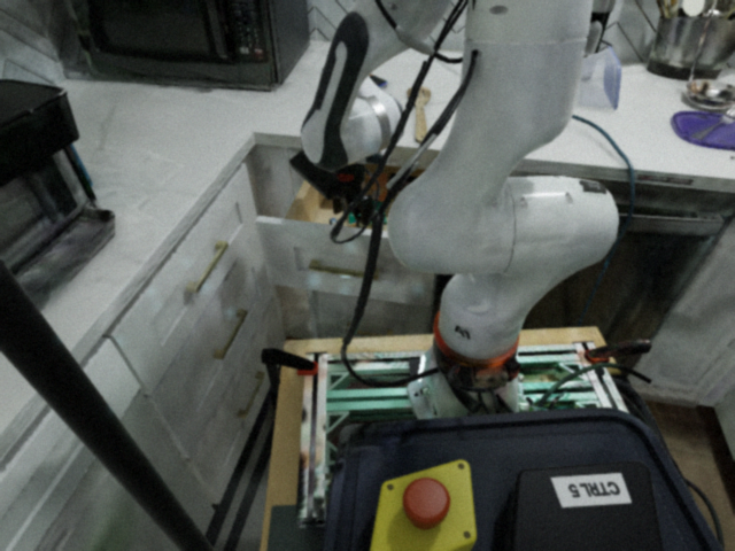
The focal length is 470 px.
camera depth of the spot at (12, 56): 1.161 m
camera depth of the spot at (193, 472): 1.119 m
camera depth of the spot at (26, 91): 0.661 m
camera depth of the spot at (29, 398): 0.583 m
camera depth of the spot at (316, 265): 0.974 m
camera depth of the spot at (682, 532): 0.463 m
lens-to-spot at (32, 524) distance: 0.641 m
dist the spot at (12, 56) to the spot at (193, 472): 1.114 m
